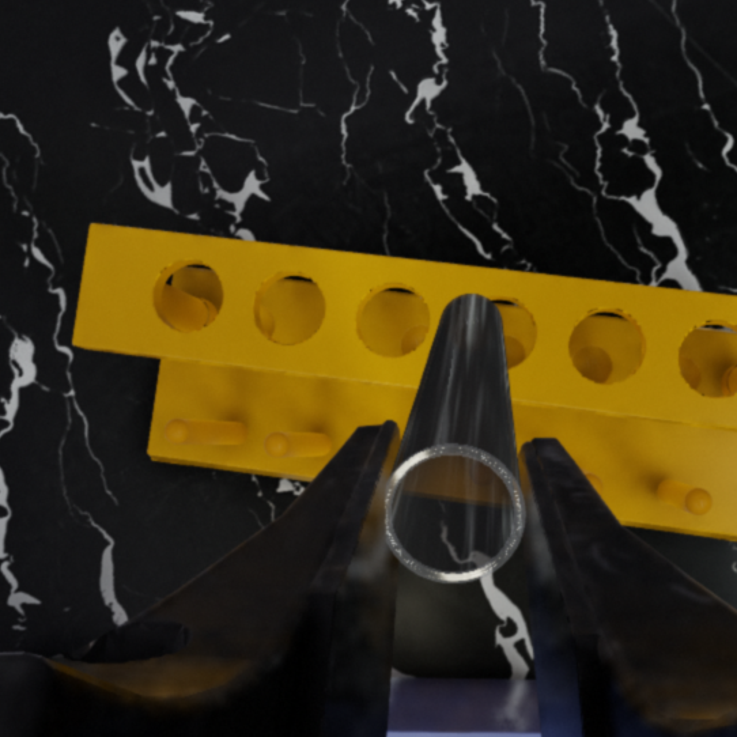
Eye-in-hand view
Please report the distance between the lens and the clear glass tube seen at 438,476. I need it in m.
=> 0.17 meters
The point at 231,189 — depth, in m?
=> 0.41 meters
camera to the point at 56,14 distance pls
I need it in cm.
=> 43 centimeters
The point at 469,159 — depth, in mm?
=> 398 millimeters
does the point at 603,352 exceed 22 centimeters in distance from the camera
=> yes
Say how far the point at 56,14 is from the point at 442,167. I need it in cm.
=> 17 centimeters
